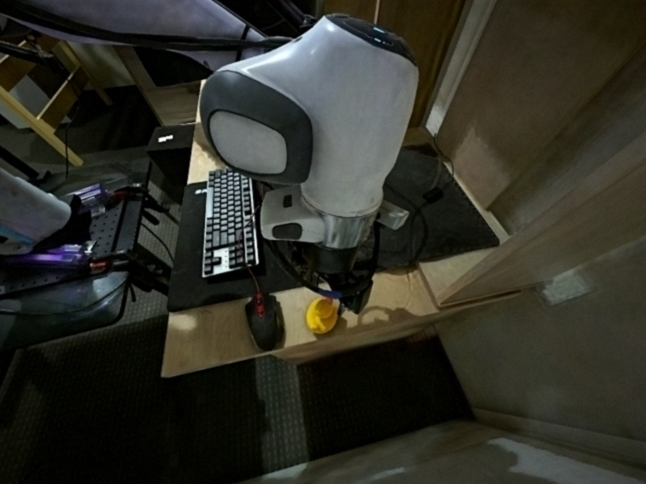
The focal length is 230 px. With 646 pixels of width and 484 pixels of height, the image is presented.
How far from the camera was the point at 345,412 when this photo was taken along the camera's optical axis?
101.1 centimetres

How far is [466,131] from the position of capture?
0.619m

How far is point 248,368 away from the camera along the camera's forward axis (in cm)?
110.8

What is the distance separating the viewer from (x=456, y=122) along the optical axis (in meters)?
0.650

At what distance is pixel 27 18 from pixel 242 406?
49.77 inches

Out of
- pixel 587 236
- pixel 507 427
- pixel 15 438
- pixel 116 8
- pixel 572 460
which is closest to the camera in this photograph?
pixel 116 8

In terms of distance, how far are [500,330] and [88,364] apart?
1.814 meters

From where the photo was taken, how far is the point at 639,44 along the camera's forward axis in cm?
31.0

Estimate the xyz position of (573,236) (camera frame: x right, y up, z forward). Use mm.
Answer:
(307, 7, 280)

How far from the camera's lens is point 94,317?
521mm

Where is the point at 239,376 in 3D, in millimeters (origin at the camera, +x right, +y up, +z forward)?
(-405, -650, 1092)

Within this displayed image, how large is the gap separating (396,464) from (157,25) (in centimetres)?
109.9

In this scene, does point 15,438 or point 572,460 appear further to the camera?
point 15,438

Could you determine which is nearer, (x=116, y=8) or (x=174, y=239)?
(x=116, y=8)

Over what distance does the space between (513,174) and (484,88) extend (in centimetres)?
22.2

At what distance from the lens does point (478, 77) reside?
55.6cm

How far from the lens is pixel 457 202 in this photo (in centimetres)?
61.8
